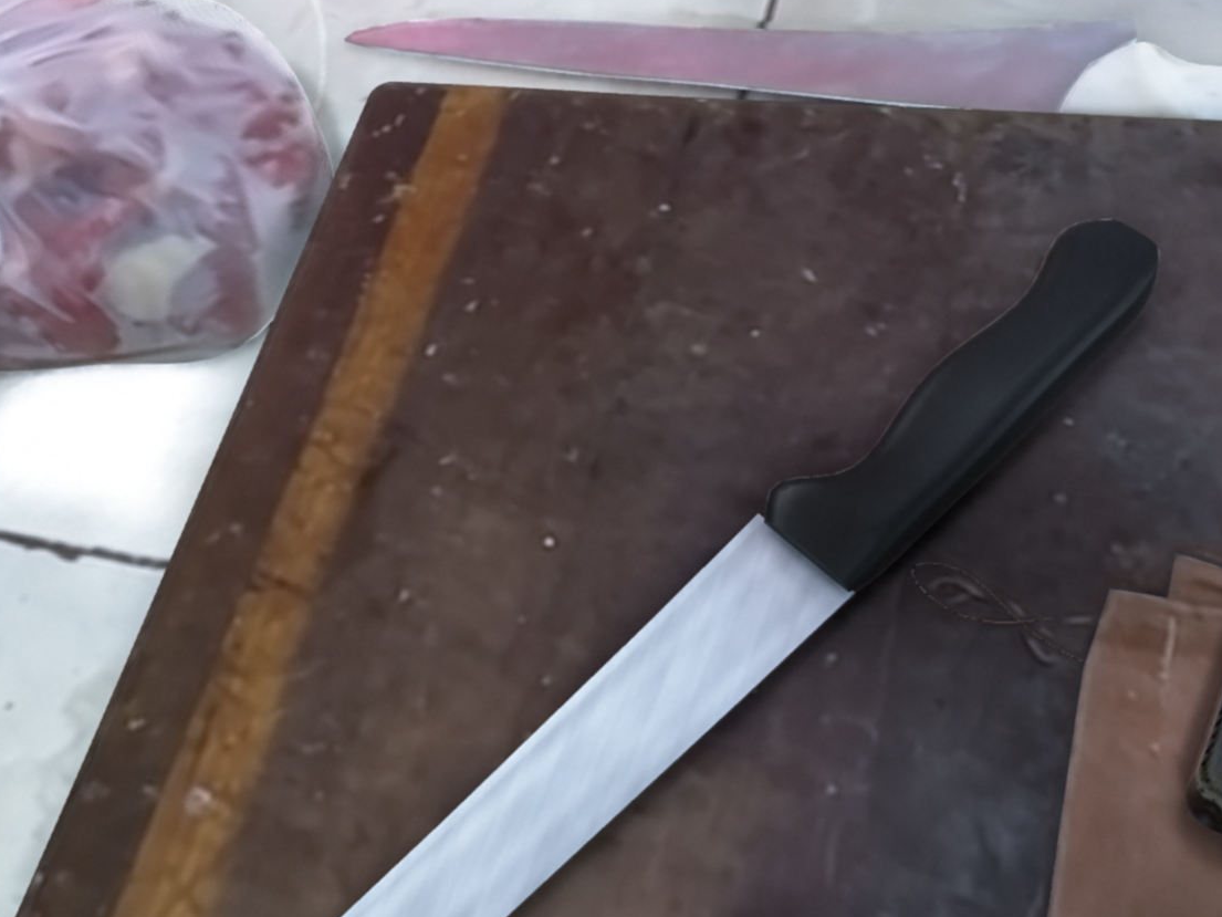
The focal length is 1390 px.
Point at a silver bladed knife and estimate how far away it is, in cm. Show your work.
Position in the image: (1050, 329)
Endpoints: (672, 598), (756, 688)
Size in pixels = √((756 − 672)² + (688 − 598)²) = 123 px
True size ≈ 3.2 cm
Depth = focal length × true size ÷ size in pixels = 1390 × 3.2 ÷ 123 = 36.2 cm
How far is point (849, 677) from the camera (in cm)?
33.7
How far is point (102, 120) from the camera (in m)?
0.42
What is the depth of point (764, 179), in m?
0.43
